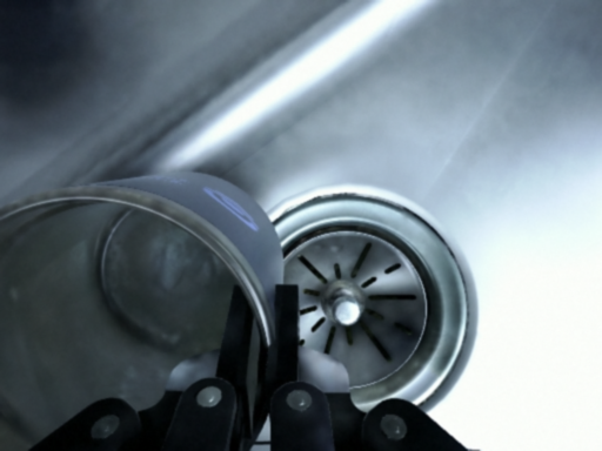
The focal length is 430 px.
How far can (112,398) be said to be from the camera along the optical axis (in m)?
0.091

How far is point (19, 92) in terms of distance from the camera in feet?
0.414

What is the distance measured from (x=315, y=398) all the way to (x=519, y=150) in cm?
16.2

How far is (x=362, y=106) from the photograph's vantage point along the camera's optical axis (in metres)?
0.202

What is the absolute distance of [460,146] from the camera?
7.95 inches

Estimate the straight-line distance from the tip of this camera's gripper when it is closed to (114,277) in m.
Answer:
0.093

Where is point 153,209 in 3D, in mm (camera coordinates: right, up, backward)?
(-35, 4, -102)

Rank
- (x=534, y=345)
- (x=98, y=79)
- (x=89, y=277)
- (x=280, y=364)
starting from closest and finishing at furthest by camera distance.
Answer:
(x=280, y=364)
(x=98, y=79)
(x=89, y=277)
(x=534, y=345)

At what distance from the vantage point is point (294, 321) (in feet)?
0.378

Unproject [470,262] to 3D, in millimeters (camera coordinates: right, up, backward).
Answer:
(81, -18, -206)

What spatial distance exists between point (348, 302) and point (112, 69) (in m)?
0.146

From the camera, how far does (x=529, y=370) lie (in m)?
0.207

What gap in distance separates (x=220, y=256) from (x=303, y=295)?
5.26 inches

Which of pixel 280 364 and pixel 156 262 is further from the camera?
pixel 156 262

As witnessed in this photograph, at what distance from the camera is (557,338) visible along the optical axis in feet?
0.670

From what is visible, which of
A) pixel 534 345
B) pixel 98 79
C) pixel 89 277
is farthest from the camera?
pixel 534 345

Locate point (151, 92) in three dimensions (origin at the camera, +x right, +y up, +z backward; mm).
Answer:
(-60, 53, -172)

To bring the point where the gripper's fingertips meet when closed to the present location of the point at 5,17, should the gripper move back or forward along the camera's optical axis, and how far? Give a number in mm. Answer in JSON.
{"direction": "back", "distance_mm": 35}

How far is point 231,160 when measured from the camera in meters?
0.208

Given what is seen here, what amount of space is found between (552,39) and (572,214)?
80 mm

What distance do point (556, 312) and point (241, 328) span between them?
164mm

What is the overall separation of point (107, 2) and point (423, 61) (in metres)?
0.137

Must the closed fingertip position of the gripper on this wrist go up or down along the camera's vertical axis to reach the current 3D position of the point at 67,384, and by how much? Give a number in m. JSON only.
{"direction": "down", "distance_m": 0.028}

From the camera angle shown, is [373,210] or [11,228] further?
[373,210]

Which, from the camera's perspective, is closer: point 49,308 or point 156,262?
point 49,308

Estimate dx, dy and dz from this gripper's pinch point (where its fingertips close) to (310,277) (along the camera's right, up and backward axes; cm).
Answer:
(1.5, -0.2, -9.6)

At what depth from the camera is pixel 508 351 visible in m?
0.207
